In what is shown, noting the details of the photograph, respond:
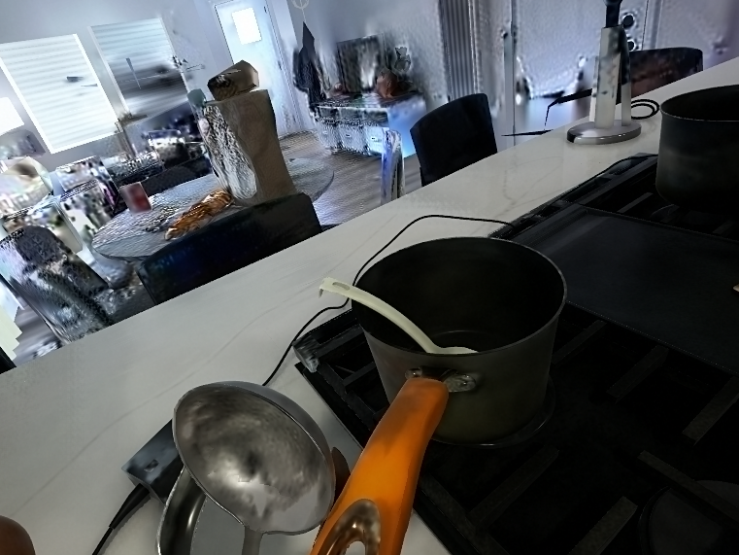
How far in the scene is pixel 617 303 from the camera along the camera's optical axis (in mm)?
460

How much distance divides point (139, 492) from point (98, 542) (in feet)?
0.162

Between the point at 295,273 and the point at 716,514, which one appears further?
the point at 295,273

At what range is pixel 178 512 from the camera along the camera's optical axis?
20.3 centimetres

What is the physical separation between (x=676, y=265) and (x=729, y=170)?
0.492 feet

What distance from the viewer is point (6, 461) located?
47.6cm

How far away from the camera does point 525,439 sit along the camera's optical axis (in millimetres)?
393

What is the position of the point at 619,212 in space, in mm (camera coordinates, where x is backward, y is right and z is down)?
(-624, 374, -97)

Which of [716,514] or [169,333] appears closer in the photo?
[716,514]

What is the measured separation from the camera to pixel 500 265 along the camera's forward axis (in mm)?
398

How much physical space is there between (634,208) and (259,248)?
0.763 m

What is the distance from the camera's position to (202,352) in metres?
0.583

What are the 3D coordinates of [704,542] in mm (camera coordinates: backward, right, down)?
(-278, 224, 178)

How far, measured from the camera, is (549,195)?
795 millimetres

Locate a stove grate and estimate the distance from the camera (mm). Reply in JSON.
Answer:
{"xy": [726, 404], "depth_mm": 327}

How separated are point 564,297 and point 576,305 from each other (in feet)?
0.623

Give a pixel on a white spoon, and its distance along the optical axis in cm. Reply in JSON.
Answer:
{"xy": [398, 317], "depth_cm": 35.3}

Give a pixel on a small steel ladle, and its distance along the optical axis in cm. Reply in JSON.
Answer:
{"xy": [288, 450], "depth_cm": 17.7}

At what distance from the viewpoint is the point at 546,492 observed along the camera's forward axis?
349mm

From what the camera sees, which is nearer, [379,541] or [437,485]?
[379,541]
